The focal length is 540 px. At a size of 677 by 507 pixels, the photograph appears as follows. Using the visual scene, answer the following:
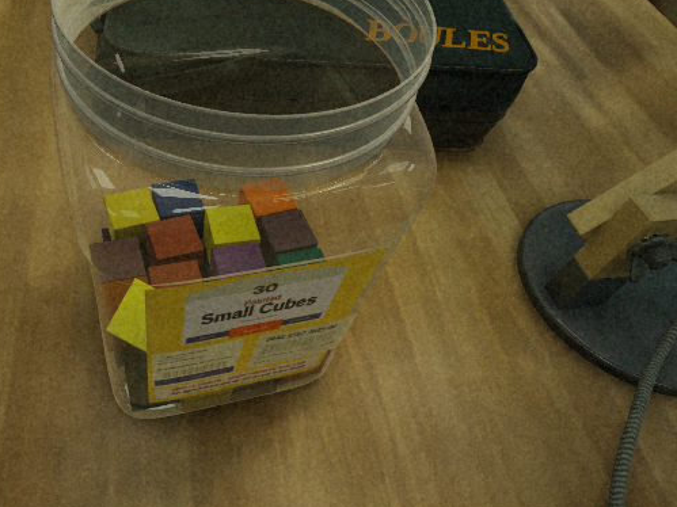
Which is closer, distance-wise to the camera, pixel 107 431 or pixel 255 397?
pixel 107 431

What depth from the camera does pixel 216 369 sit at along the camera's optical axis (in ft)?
0.77

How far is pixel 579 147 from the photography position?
0.50 meters

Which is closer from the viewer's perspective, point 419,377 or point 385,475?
point 385,475

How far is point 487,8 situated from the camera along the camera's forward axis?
0.44 meters

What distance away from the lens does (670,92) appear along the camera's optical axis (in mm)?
579

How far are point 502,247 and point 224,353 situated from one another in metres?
0.24

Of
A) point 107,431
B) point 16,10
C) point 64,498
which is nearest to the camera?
point 64,498

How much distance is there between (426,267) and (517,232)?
81mm

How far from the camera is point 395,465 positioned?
0.29 meters

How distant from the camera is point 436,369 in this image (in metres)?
0.33

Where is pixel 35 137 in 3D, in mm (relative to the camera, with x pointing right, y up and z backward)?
(-221, 85, -361)

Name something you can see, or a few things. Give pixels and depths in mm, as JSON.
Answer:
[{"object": "desk lamp", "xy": [616, 301], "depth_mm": 385}, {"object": "clear jar", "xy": [265, 161], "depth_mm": 141}]

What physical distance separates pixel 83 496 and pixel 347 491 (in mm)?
128

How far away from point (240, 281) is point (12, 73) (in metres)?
0.35

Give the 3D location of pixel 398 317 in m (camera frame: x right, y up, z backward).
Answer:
(0.032, -0.040, -0.345)

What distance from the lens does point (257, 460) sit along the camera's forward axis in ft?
0.88

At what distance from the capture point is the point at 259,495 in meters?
0.26
